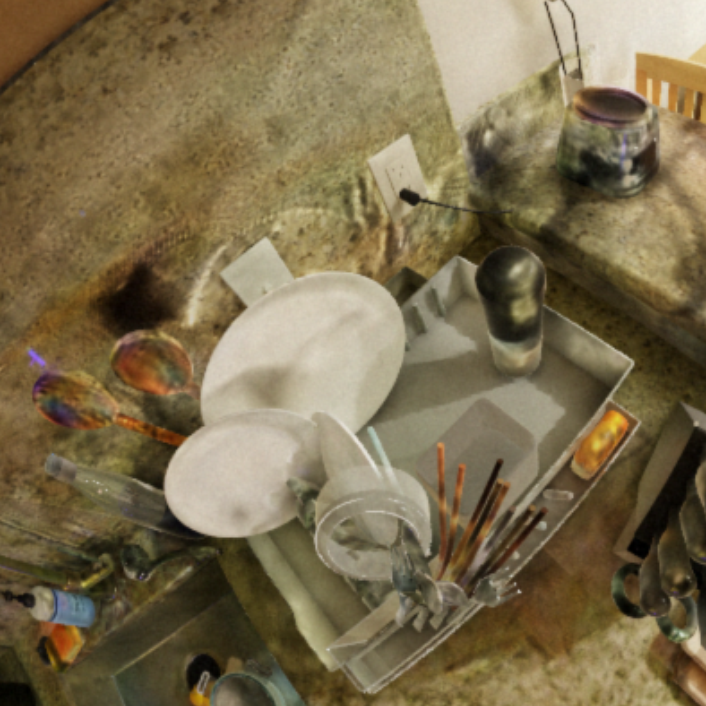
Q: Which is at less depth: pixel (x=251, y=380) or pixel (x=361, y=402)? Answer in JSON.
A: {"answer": "pixel (x=251, y=380)"}
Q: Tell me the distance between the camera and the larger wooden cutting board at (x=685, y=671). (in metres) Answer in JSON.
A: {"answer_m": 0.268}
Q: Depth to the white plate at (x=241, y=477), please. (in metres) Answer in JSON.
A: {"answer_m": 0.464}
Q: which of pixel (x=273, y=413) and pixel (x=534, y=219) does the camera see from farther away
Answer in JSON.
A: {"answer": "pixel (x=534, y=219)"}
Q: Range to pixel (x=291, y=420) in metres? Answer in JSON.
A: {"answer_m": 0.439}
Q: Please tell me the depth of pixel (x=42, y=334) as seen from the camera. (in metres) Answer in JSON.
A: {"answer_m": 0.384}
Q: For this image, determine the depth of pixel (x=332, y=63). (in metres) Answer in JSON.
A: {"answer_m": 0.400}
